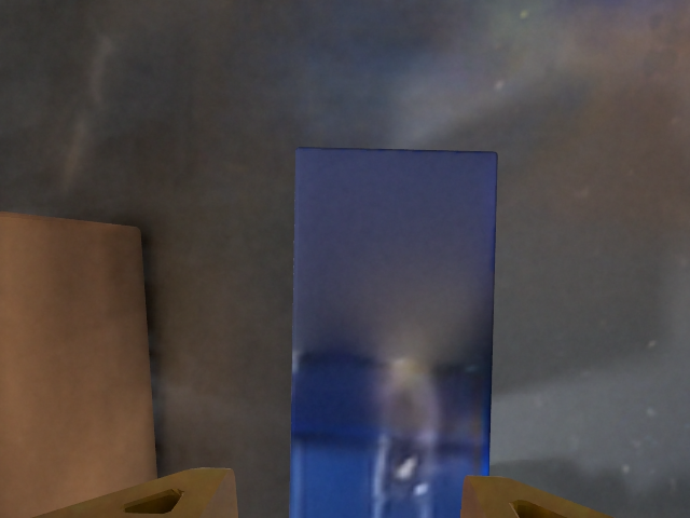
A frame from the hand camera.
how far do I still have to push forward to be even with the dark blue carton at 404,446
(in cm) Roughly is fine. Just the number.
7
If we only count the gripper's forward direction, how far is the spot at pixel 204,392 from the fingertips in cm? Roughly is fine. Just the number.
21
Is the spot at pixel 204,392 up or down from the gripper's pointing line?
down
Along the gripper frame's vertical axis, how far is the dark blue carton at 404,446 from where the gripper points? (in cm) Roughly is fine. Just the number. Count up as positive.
-6
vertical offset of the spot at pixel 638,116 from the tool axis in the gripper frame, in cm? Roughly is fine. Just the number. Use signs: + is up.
-3
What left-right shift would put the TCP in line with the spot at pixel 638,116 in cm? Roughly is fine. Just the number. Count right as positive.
13
